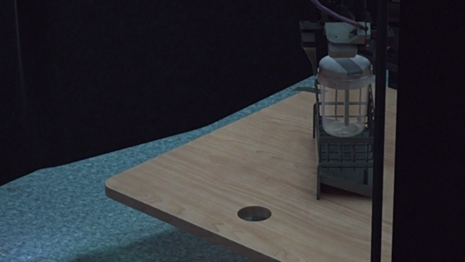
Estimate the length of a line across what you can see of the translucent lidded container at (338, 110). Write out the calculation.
Real span ≈ 7.0 cm
Endpoints: (321, 110), (366, 110)
Apparent span = 366 − 321 = 45 px
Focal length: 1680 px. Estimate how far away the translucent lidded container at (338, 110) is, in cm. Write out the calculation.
Distance = focal length × real span ÷ apparent span = 1680 × 7.0 ÷ 45 = 261.3 cm
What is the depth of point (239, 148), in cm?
270.9
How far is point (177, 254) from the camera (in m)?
3.651
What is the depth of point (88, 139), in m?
3.679
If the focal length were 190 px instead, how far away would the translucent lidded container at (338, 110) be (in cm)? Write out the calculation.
Distance = focal length × real span ÷ apparent span = 190 × 7.0 ÷ 45 = 29.6 cm
